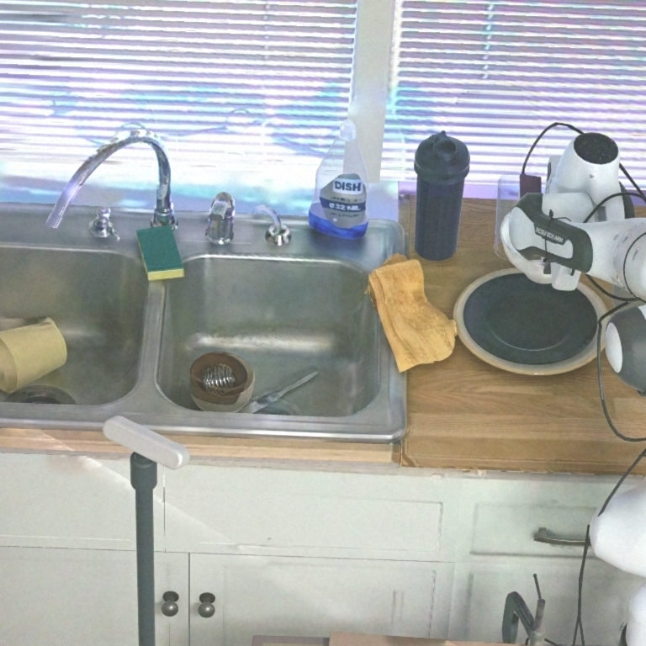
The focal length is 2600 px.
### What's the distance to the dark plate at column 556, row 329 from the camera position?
4.29 m

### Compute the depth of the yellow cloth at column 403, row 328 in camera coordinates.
4.22 m

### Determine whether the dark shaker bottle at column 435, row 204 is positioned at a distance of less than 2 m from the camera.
No

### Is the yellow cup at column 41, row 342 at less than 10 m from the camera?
Yes

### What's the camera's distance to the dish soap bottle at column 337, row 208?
4.41 m

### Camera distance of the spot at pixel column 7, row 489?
4.12 m

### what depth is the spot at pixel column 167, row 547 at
4.20 m

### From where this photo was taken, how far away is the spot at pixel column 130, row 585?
4.27 m

